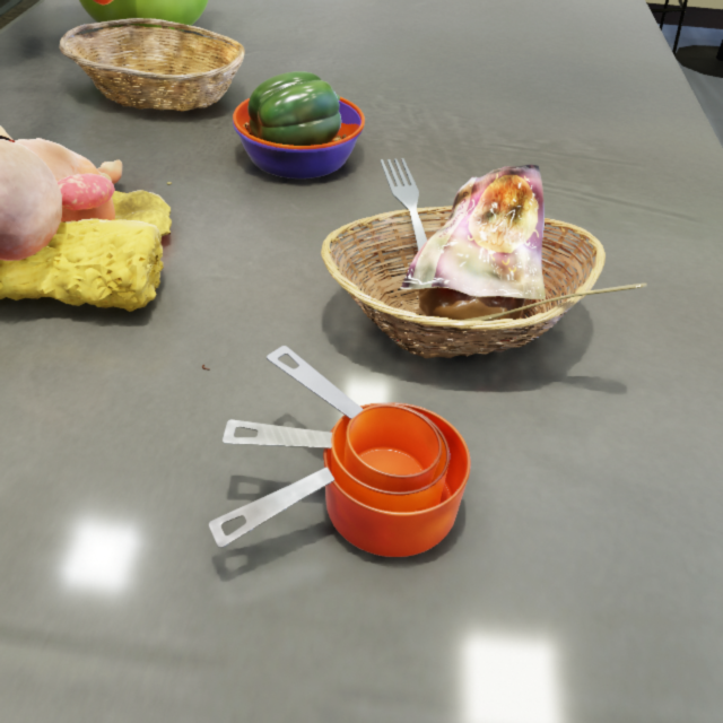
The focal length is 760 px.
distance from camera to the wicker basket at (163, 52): 96.5 cm
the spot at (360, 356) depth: 59.8 cm
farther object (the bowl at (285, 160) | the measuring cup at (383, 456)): The bowl
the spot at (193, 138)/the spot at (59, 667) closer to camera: The spot at (59, 667)
